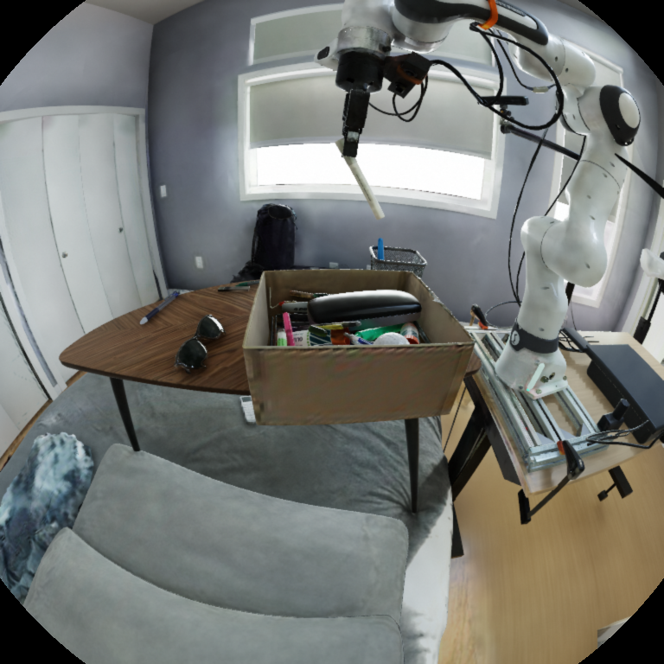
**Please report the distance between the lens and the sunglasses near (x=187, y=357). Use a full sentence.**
The depth of the sunglasses near (x=187, y=357) is 0.358 meters.

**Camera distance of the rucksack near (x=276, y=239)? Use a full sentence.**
The rucksack near (x=276, y=239) is at a depth of 1.996 meters.

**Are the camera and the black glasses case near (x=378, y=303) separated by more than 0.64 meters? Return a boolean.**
False

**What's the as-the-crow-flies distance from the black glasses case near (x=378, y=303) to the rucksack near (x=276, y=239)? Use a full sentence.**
The distance separating the black glasses case near (x=378, y=303) and the rucksack near (x=276, y=239) is roughly 1.812 meters.

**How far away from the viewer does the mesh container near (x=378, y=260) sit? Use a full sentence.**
Relative to the camera, the mesh container near (x=378, y=260) sits at a depth of 0.470 meters.

